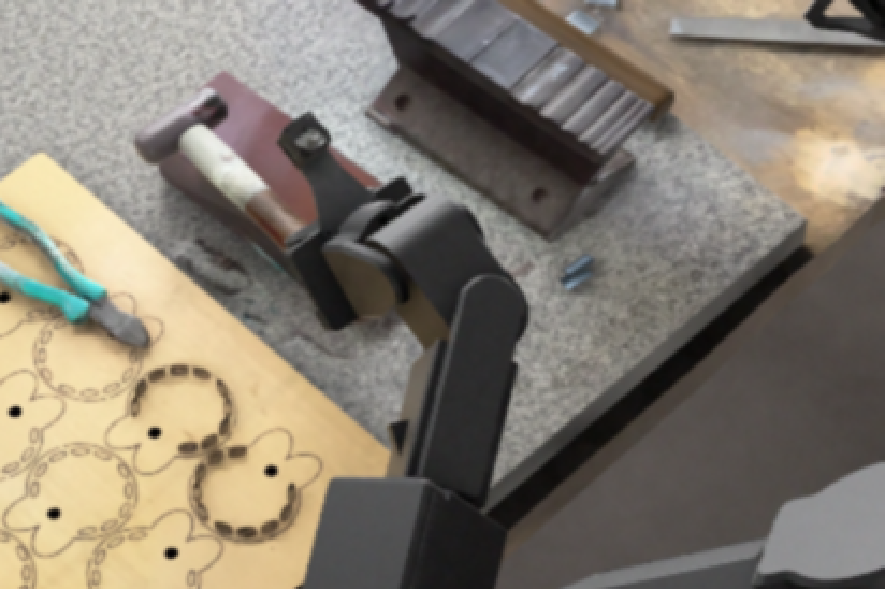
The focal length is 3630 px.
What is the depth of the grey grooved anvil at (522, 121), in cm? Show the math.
Real size ≈ 21.0 cm
Edge pixels: (382, 27), (612, 182)
Size in the image = √((612 − 382)² + (182 − 27)²) = 277 px
Depth = focal length × real size / size in the image = 3630 × 21.0 / 277 = 275.2 cm
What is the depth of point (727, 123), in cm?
277.6
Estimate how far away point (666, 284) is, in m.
2.656
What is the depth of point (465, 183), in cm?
271.1
